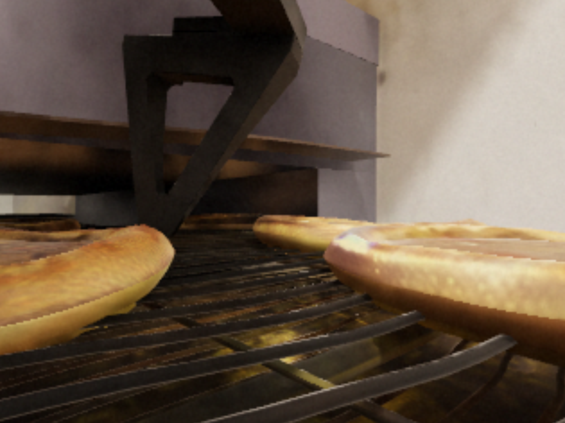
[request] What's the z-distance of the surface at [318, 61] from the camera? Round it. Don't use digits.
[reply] thirty-four centimetres
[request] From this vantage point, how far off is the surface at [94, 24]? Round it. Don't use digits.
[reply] eighteen centimetres
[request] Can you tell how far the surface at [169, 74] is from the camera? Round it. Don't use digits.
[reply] twelve centimetres
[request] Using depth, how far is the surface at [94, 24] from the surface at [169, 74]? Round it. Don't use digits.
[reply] eleven centimetres
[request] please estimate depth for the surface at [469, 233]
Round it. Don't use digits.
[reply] fourteen centimetres
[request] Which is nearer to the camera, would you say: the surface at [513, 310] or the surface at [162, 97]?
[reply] the surface at [513, 310]
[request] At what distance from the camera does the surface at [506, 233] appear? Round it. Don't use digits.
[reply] fourteen centimetres
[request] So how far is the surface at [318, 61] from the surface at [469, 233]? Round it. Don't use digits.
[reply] twenty-five centimetres
